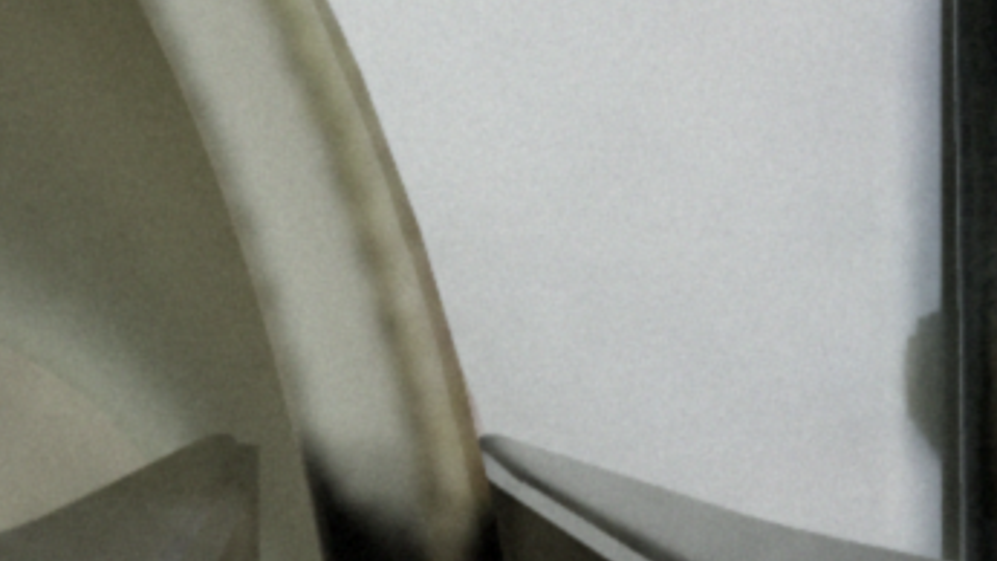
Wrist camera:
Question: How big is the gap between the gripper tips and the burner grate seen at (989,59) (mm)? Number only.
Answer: 139

